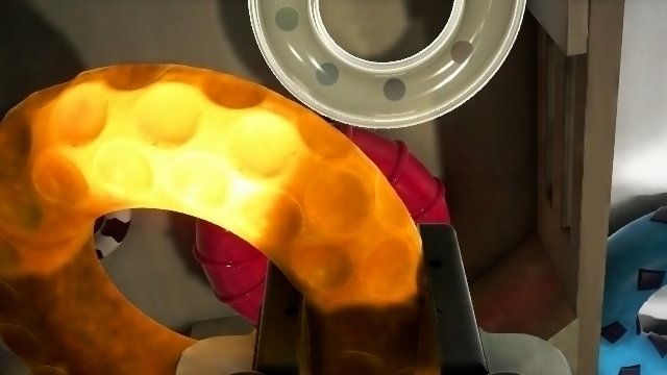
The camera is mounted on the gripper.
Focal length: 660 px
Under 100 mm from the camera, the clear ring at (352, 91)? No.
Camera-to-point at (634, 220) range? 264 mm.
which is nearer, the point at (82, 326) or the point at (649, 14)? The point at (82, 326).
